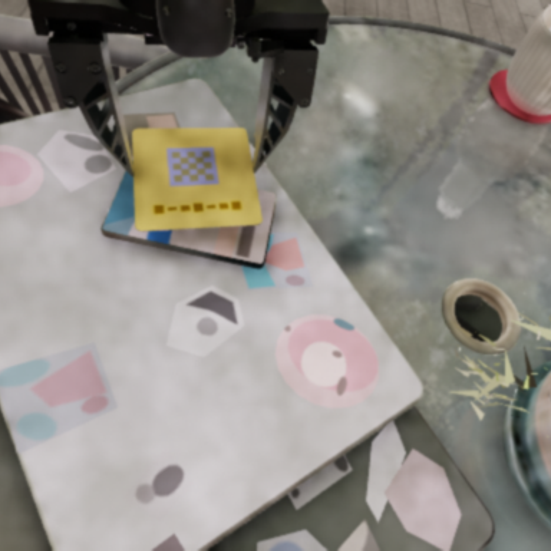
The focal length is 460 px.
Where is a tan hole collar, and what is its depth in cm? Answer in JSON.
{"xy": [449, 300], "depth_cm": 38.2}
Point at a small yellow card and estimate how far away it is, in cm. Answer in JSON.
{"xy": [182, 187], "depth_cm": 29.7}
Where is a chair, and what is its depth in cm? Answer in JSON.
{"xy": [6, 29], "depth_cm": 46.8}
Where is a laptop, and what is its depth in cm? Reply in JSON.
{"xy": [162, 419], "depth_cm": 25.3}
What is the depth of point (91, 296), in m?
0.279
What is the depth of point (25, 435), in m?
0.236
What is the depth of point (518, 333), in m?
0.379
